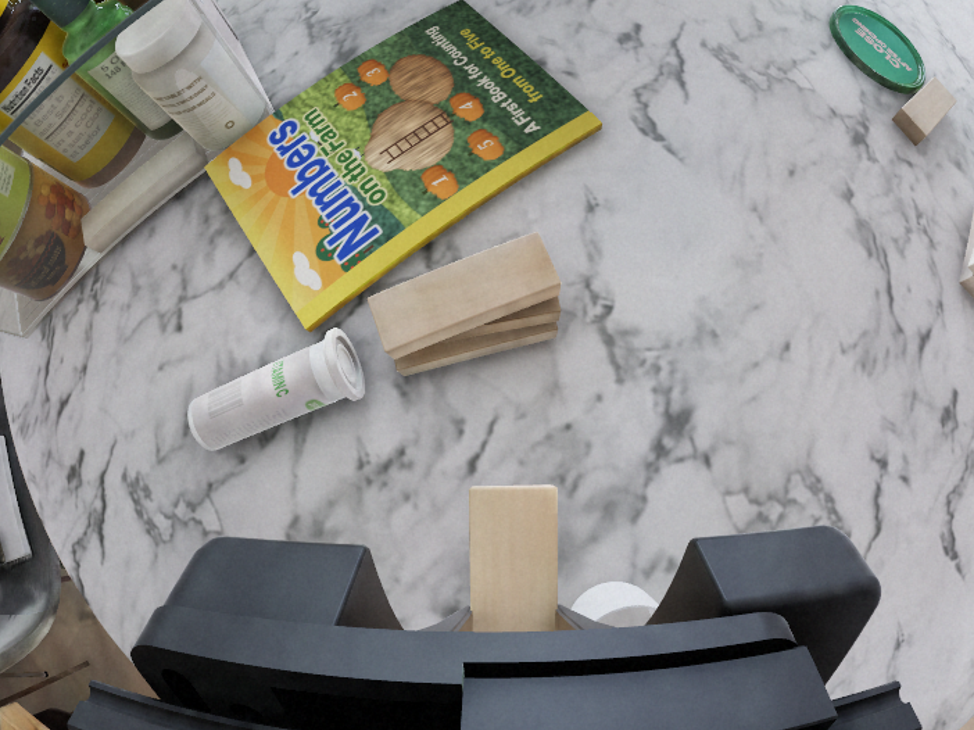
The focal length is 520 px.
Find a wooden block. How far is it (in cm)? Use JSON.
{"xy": [507, 584], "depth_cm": 14.2}
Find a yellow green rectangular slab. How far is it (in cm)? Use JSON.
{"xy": [361, 199], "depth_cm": 25.2}
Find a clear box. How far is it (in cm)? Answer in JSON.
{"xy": [33, 225], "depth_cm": 20.7}
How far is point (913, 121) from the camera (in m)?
0.225
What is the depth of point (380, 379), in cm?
24.8
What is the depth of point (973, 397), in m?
0.219
